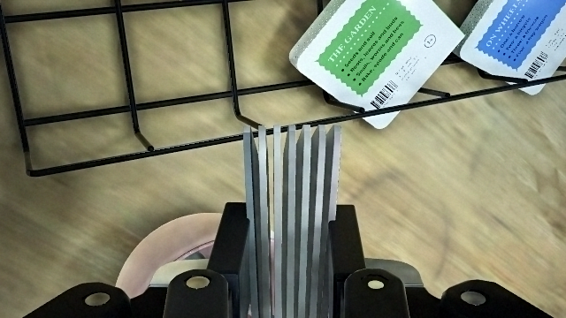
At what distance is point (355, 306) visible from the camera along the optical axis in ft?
0.393

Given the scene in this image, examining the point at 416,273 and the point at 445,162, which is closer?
the point at 416,273

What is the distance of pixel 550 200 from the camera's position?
1.847 ft

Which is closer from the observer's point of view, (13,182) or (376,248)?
(13,182)

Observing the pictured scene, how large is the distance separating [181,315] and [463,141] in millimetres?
432

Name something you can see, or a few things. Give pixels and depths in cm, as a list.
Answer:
- black wire rack (94, 113): 39.8 cm

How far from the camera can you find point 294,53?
413mm

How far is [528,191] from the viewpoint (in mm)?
551

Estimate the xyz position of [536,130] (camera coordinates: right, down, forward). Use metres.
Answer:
(0.210, -0.024, 0.543)

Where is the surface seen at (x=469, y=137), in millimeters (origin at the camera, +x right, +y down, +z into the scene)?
(147, -17, 517)

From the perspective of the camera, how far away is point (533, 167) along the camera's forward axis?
1.801 ft

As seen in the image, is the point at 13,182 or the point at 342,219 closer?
the point at 342,219

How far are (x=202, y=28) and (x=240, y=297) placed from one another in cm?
30.5

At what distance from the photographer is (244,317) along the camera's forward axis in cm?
15.0

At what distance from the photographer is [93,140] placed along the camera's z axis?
0.405 m

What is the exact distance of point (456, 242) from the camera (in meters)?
0.531

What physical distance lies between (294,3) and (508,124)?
0.696 ft

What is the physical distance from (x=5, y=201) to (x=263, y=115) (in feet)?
0.562
